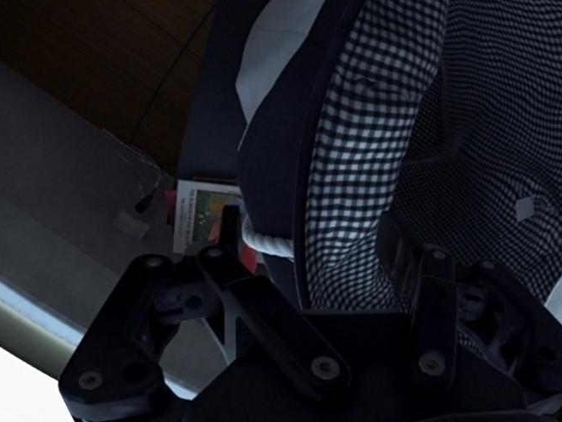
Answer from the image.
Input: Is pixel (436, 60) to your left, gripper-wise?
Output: No.
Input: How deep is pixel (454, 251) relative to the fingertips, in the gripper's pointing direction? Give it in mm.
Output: It's 204 millimeters.
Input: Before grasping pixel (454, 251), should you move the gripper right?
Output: Yes.
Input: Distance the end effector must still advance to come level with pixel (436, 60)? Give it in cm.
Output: 6.5 centimeters ahead.
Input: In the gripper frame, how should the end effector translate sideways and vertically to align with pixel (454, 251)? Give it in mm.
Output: It's 228 millimeters to the right and 139 millimeters down in the gripper's frame.
